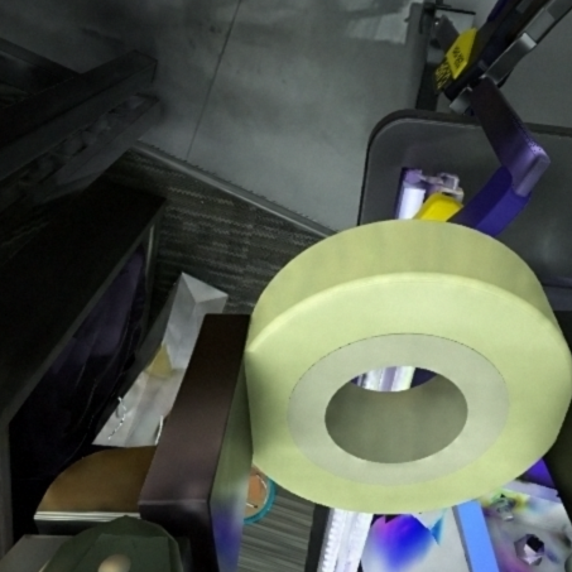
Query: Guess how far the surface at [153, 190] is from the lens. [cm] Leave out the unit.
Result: 125.6
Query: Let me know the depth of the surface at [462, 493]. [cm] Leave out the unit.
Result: 8.7
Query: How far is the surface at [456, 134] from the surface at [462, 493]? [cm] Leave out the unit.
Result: 19.6
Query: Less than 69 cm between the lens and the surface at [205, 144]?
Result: no
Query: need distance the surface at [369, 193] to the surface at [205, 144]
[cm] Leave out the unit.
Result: 97.6
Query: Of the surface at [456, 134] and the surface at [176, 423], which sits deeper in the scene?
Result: surface at [456, 134]
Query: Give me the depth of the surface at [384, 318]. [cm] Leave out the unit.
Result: 7.0
